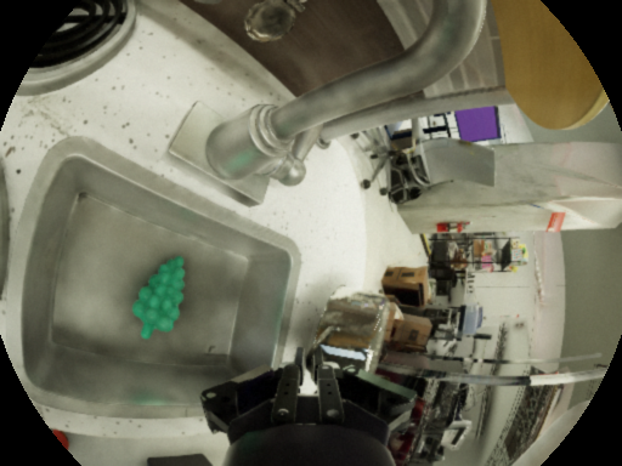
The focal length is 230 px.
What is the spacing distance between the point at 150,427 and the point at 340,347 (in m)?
0.189

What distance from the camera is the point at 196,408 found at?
0.132 m

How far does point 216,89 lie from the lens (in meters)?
0.163

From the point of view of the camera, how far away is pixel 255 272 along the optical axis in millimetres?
257

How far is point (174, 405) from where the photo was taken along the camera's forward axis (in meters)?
0.118

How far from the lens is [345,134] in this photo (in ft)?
0.843

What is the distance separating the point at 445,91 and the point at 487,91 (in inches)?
1.79

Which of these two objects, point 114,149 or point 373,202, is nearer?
point 114,149

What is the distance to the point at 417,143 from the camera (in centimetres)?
139.5

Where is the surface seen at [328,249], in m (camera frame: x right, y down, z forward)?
(0.023, 0.021, 0.290)

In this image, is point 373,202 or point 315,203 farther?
point 373,202

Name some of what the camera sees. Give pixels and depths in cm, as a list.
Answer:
- green toy (156, 310): 14.9 cm
- desk chair (439, 165): 151.8 cm
- tap spout (328, 102): 9.3 cm
- open carton (408, 280): 179.0 cm
- hanging utensil (267, 16): 10.9 cm

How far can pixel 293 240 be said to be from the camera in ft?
0.784

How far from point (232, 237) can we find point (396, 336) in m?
1.508

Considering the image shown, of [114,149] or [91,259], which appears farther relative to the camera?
[91,259]

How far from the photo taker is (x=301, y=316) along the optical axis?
24.5 cm

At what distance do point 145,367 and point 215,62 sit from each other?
0.301 metres

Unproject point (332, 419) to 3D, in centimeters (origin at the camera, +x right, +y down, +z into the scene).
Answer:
(1.0, 9.0, 8.3)
